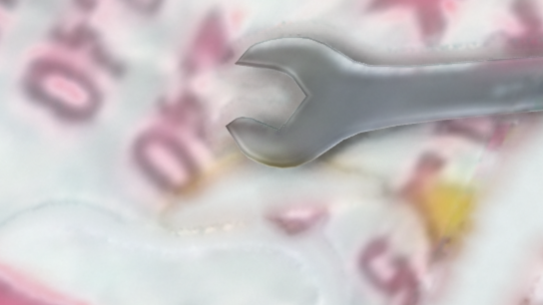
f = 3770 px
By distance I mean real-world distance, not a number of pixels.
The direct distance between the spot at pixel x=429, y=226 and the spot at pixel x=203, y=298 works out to 1.7 inches.
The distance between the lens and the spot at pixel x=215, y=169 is 27.0 inches.
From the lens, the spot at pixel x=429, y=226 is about 26.9 inches away.
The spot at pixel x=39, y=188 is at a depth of 27.1 inches.
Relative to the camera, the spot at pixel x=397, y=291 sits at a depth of 26.8 inches.
